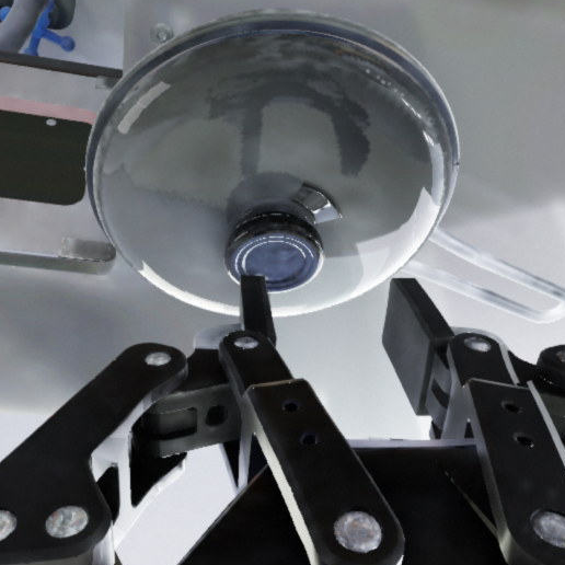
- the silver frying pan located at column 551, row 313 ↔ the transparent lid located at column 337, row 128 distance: 15.4 cm.
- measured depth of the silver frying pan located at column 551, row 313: 27.1 cm.
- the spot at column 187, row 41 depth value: 16.1 cm.
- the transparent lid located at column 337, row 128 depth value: 17.0 cm.
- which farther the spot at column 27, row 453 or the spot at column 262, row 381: The spot at column 262, row 381.
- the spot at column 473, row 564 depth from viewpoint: 7.7 cm.
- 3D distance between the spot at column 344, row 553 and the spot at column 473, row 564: 1.9 cm.
